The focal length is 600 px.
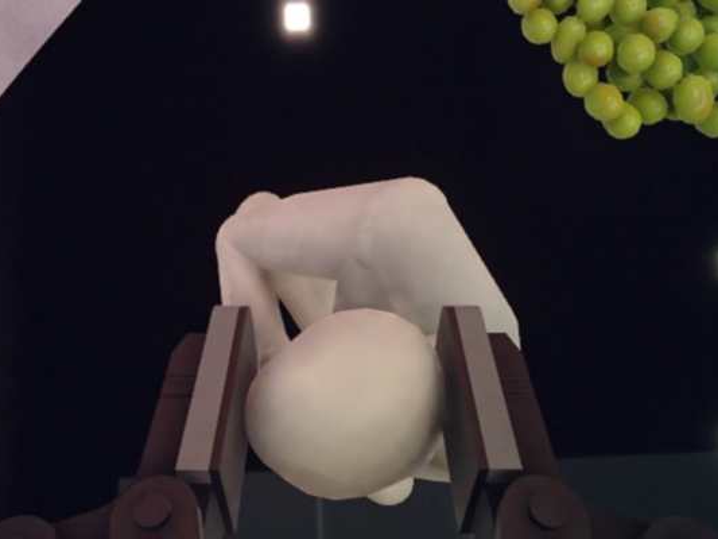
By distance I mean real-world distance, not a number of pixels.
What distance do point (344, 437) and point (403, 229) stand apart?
6.2cm

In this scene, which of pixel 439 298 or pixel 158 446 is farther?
pixel 439 298

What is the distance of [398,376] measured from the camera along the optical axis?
10.4cm

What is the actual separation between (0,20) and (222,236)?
79.3cm

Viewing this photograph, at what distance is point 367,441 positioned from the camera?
0.336 feet

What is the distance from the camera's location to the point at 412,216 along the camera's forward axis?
0.490 ft

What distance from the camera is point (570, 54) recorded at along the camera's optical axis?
383 mm

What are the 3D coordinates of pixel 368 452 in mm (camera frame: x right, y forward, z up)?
(2, 103, -32)

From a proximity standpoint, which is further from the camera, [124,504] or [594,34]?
[594,34]

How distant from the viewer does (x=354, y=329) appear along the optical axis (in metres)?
0.11

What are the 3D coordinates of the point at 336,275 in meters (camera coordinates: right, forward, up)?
(-0.006, 0.164, -0.002)

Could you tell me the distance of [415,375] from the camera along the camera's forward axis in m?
0.11

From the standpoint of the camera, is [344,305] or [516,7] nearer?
[344,305]

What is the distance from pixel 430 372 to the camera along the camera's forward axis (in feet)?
0.36

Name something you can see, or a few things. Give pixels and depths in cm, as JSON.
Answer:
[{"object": "seated figurine", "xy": [373, 346], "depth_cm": 10.5}]

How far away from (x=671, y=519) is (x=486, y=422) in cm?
2.8

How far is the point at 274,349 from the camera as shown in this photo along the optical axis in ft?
0.40

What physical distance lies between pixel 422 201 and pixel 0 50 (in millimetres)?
850
